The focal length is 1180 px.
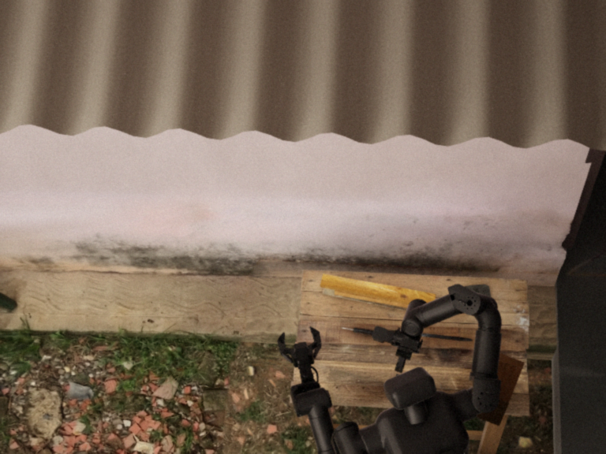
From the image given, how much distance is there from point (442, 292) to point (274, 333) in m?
1.089

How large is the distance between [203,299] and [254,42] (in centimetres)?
279.6

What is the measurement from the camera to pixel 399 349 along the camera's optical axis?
163.25 inches

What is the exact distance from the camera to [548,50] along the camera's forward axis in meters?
2.739

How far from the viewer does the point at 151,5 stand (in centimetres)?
288.2

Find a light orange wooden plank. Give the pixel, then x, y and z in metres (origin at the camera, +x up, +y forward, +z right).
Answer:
(337, 292), at (-0.252, 4.500, 0.131)

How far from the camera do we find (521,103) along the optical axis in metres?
2.732

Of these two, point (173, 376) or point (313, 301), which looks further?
point (173, 376)

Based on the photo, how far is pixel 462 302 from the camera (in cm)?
384.9

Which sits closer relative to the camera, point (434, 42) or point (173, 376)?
point (434, 42)

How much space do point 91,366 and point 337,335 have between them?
4.875 feet

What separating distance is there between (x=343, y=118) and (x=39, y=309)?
3.146 metres

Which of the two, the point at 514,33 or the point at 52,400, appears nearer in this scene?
the point at 514,33

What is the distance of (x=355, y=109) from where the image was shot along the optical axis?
2742 mm

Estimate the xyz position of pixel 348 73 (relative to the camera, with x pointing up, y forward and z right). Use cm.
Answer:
(36.0, 275.5, 10.6)

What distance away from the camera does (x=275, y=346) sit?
542.3cm

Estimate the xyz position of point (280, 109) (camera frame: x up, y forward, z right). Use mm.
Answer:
(277, 2756, -53)

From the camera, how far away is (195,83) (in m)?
2.771
